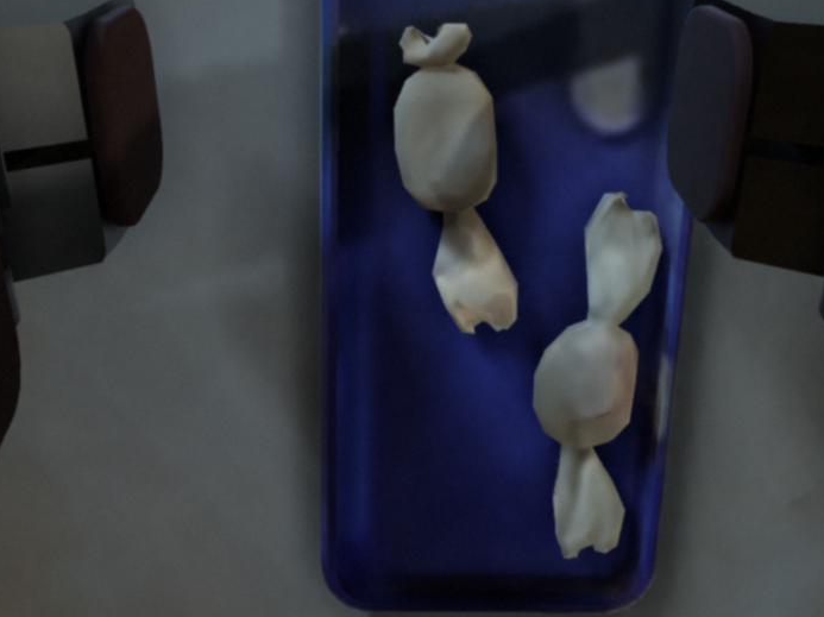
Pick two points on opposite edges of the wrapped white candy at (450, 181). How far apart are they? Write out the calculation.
True size ~ 6.2 cm
Edges: (432, 38), (471, 332)
Size in the image = sqrt((471 - 432)**2 + (332 - 38)**2) = 297 px
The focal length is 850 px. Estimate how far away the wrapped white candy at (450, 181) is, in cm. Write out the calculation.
Depth = focal length * true size / size in the image = 850 * 6.2 / 297 = 17.7 cm
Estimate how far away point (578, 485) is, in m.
0.190
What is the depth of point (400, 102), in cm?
17.0
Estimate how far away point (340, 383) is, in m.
0.192
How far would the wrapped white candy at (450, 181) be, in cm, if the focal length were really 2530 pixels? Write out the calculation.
Depth = focal length * true size / size in the image = 2530 * 6.2 / 297 = 52.8 cm
